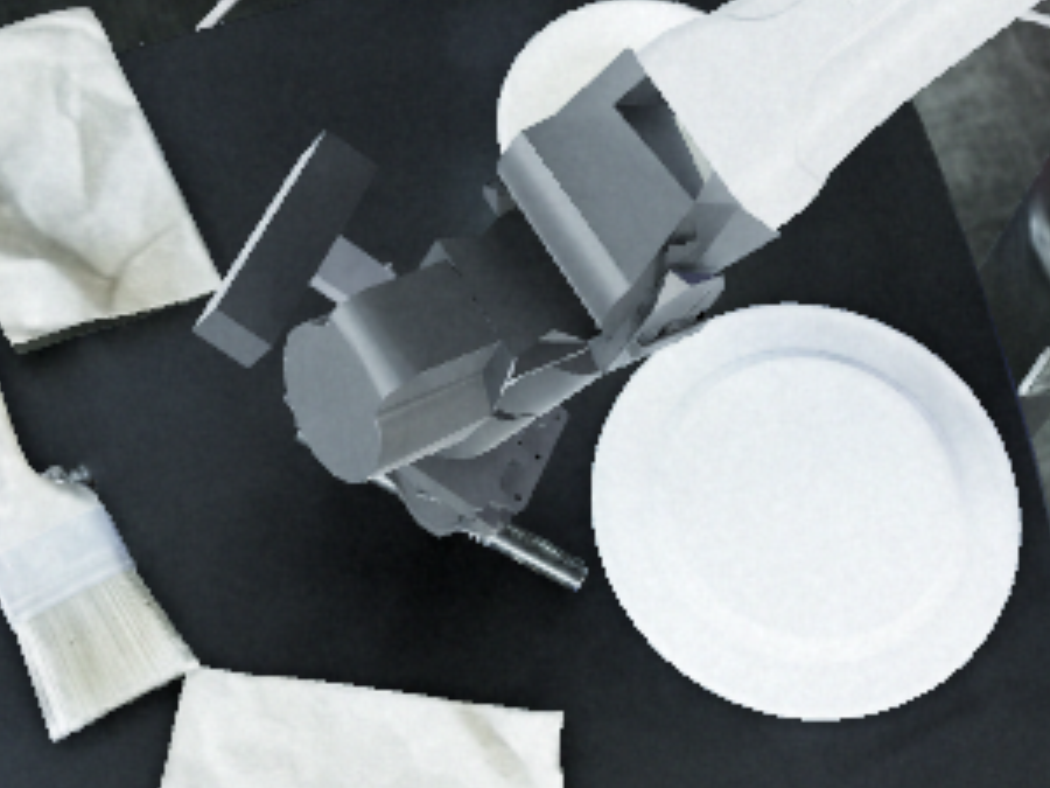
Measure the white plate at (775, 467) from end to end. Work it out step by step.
Physical span ≈ 19.2 cm
Opposite edges: (592, 511), (1018, 511)
Span in the image = 1018 − 592 = 426 px
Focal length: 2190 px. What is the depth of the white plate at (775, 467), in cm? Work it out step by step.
Distance from the camera = focal length × physical span / span in the image = 2190 × 19.2 / 426 = 98.7 cm
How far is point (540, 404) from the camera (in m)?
0.789
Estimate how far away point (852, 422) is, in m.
0.985
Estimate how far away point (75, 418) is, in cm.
97.6
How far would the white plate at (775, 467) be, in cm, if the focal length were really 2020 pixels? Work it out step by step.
Distance from the camera = focal length × physical span / span in the image = 2020 × 19.2 / 426 = 91.0 cm
